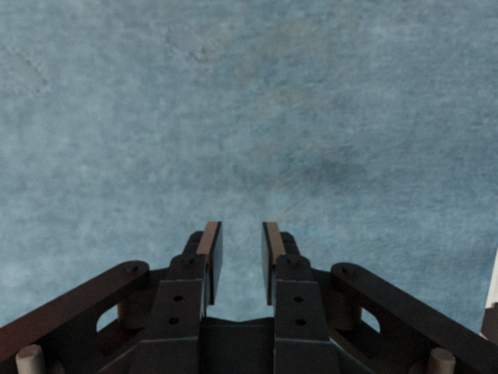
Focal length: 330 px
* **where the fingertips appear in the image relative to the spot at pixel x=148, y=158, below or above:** below
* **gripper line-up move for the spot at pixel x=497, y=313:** right: 0.258m, then down: 0.145m
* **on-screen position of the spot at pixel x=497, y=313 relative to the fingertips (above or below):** below
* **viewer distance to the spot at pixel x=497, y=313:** 0.336m
